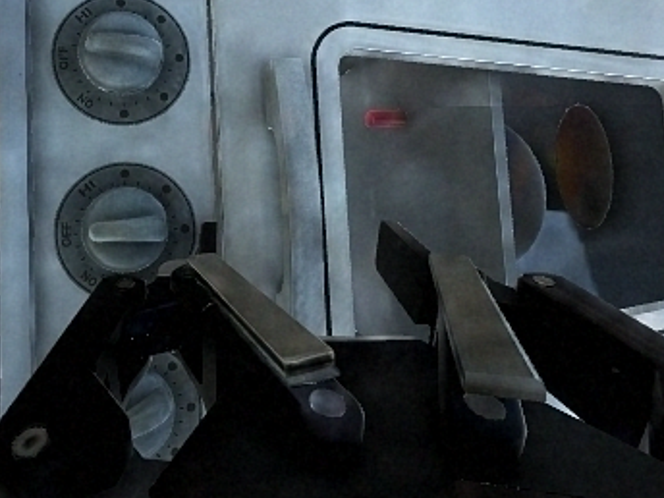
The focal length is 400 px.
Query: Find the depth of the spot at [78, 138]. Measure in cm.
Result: about 14.0 cm
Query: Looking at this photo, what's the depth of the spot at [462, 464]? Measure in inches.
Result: about 3.1 in
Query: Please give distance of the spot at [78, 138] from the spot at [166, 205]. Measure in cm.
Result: about 4.7 cm
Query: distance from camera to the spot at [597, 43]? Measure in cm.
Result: about 23.2 cm
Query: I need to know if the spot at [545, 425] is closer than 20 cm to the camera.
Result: yes
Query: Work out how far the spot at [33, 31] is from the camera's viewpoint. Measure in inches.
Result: about 5.0 in
